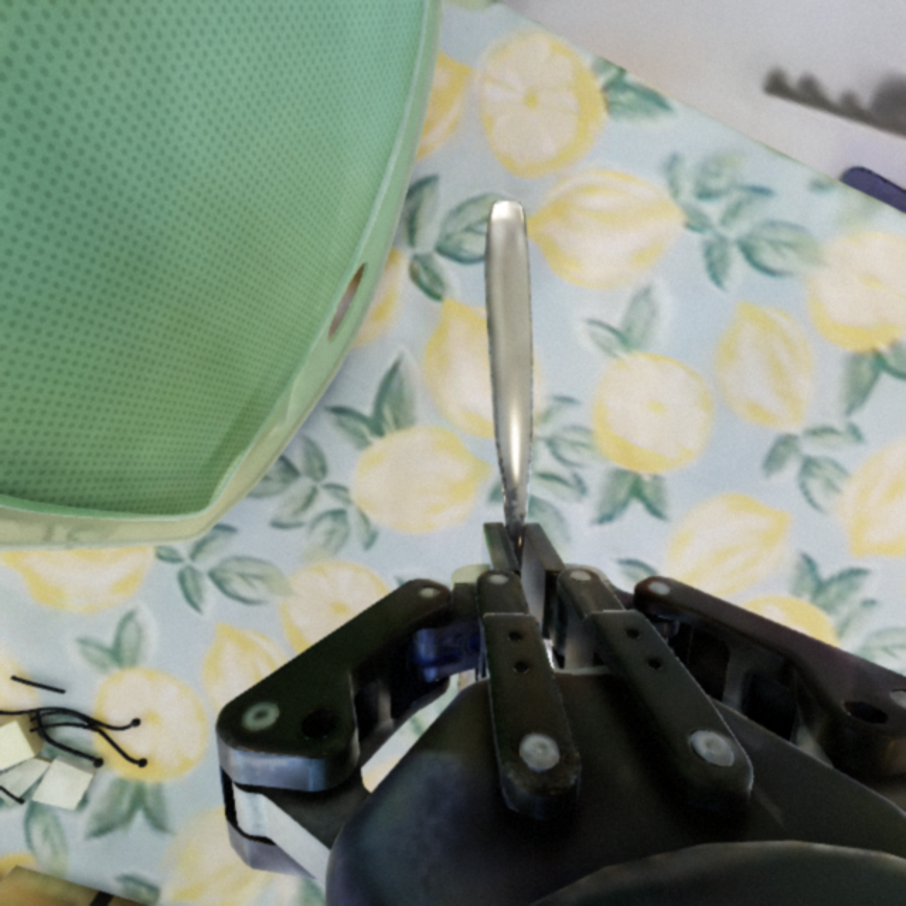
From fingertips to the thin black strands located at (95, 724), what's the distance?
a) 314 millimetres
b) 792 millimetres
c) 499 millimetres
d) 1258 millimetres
a
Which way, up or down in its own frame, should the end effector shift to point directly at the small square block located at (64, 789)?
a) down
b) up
a
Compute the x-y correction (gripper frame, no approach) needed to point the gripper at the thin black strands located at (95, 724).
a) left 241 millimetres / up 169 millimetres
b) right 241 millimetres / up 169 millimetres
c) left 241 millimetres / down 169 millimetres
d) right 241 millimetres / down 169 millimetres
c
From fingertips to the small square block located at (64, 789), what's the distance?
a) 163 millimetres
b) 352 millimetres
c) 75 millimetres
b
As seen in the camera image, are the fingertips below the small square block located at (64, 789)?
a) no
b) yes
a
